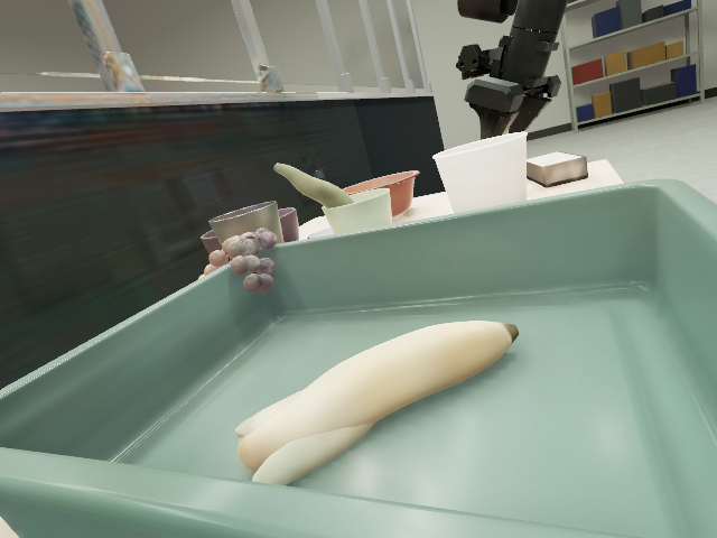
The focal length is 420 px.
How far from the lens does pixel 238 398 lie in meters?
0.282

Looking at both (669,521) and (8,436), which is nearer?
(669,521)

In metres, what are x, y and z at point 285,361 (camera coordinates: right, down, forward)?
(-0.055, 0.069, 0.316)

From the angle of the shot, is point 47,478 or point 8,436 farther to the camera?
point 8,436

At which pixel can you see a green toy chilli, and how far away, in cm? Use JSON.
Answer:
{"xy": [342, 198], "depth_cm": 45.9}

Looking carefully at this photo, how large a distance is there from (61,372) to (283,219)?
1.192ft

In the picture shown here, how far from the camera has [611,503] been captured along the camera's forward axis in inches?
5.73

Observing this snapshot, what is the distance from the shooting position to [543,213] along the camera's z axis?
29.3 centimetres

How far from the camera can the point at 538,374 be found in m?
0.222

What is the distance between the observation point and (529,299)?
0.306 meters

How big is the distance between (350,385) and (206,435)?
10.5 cm

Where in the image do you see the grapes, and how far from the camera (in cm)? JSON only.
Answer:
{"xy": [268, 239], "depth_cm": 38.6}

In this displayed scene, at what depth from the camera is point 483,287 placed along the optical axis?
325mm

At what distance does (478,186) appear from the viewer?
1.268 feet

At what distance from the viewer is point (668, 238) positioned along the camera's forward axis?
0.773ft

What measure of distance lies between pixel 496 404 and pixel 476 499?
0.057 m

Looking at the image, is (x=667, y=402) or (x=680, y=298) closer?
(x=667, y=402)

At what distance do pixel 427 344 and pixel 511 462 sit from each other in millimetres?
67

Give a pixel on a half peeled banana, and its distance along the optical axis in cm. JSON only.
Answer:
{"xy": [384, 374], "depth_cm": 21.1}

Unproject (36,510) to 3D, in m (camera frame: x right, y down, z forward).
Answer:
(-0.132, 0.099, 0.172)
